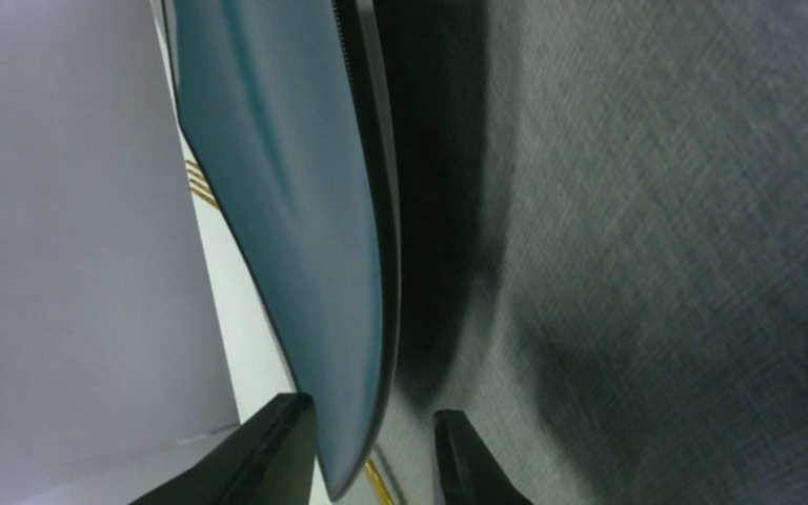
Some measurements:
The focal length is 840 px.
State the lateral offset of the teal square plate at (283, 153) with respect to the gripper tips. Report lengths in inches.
The side-to-side move that centers the gripper on the teal square plate is 1.2 inches to the left.
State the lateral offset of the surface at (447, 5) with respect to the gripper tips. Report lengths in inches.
The side-to-side move that centers the gripper on the surface at (447, 5) is 0.4 inches to the right.
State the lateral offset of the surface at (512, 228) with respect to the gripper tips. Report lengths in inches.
The side-to-side move that centers the gripper on the surface at (512, 228) is 0.9 inches to the right.
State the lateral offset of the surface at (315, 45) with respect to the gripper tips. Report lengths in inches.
The side-to-side move that centers the gripper on the surface at (315, 45) is 0.6 inches to the left.
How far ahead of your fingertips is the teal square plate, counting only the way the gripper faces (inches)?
The forward distance from the fingertips along the tool axis to the teal square plate is 3.7 inches.
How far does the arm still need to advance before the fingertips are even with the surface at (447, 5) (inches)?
The approach-axis offset between the TCP and the surface at (447, 5) is 1.7 inches.
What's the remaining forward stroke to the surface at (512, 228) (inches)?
Ignoring sideways offset, the surface at (512, 228) is ahead of the fingertips along the gripper's pointing direction by 0.7 inches.
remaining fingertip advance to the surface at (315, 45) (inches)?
The fingertips would come level with the surface at (315, 45) after a forward move of 2.7 inches.
